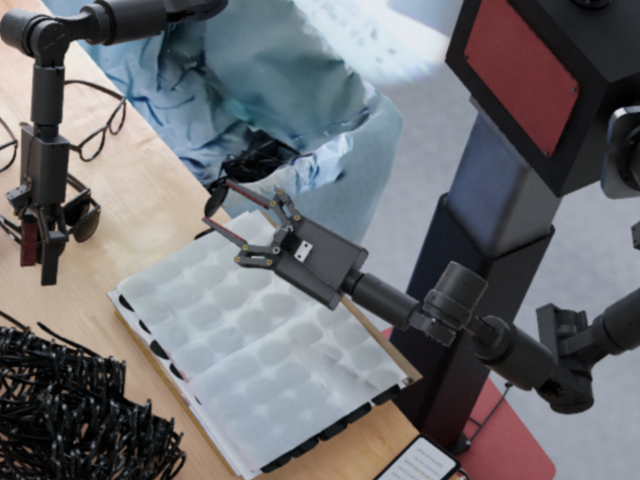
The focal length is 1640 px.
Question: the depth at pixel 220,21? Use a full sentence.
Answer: Relative to the camera, pixel 220,21 sits at a depth of 3.30 meters.

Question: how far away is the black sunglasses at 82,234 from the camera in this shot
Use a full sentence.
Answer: The distance between the lens and the black sunglasses at 82,234 is 2.67 meters.

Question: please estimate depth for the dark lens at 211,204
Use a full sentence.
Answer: The distance between the camera and the dark lens at 211,204 comes out to 2.32 meters.

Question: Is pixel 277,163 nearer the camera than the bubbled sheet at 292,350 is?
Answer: no

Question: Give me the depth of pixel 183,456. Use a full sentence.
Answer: Judging by eye, pixel 183,456 is 2.45 meters from the camera.

